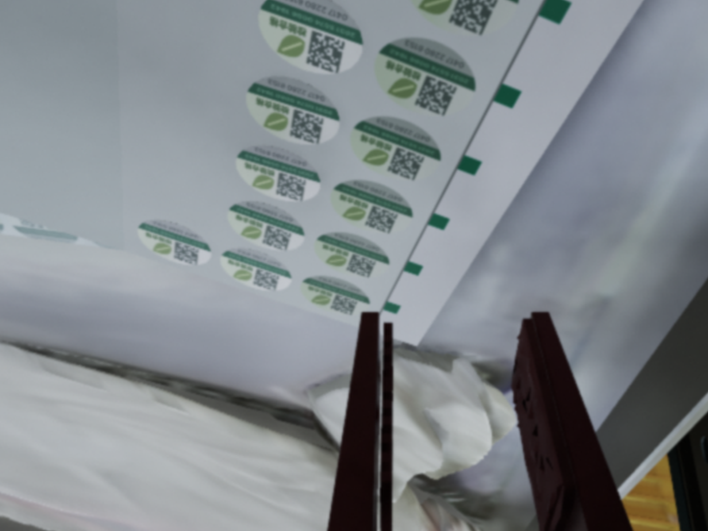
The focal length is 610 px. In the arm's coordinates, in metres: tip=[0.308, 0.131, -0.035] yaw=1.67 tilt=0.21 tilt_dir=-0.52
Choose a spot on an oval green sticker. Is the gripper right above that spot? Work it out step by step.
Oval green sticker: at (306, 41)
Going straight down, the gripper lands at: (463, 221)
Gap right in the image ≈ -0.038 m
Gap up in the image ≈ 0.048 m
Image right, in the arm's axes = (cos(yaw), sin(yaw)) = (cos(1.67), sin(1.67)) = (-0.099, 0.995)
Image up, in the arm's axes = (-sin(yaw), cos(yaw)) = (-0.995, -0.099)
Move = gap right × image right + gap up × image up = -0.038 × (-0.099, 0.995) + 0.048 × (-0.995, -0.099) = (-0.044, -0.043) m
New position = tip + move = (0.308, 0.131) + (-0.044, -0.043) = (0.264, 0.088) m
Distance to move = √((-0.044)² + (-0.043)²) = 0.062 m
Lined up (within 0.02 m)? 0.062 ≥ 0.02, so no
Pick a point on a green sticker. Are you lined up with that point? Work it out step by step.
Green sticker: at (291, 120)
Going straight down, the gripper lands at: (463, 221)
Gap right in the image ≈ -0.044 m
Gap up in the image ≈ 0.028 m
Image right, in the arm's axes = (cos(yaw), sin(yaw)) = (cos(1.67), sin(1.67)) = (-0.099, 0.995)
Image up, in the arm's axes = (-sin(yaw), cos(yaw)) = (-0.995, -0.099)
Move = gap right × image right + gap up × image up = -0.044 × (-0.099, 0.995) + 0.028 × (-0.995, -0.099) = (-0.024, -0.047) m
New position = tip + move = (0.308, 0.131) + (-0.024, -0.047) = (0.284, 0.084) m
Distance to move = √((-0.024)² + (-0.047)²) = 0.053 m
Lined up (within 0.02 m)? 0.053 ≥ 0.02, so no
